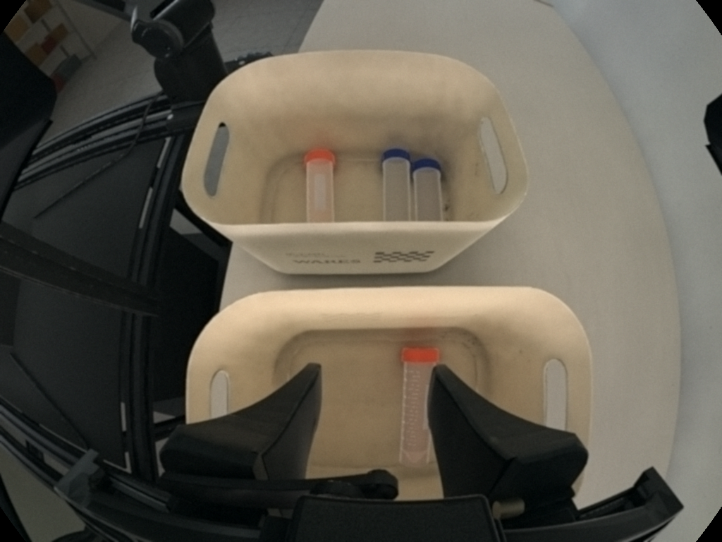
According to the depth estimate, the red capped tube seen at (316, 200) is 298 mm from the camera.
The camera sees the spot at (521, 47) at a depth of 447 mm.
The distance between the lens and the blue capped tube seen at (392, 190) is 303 mm.
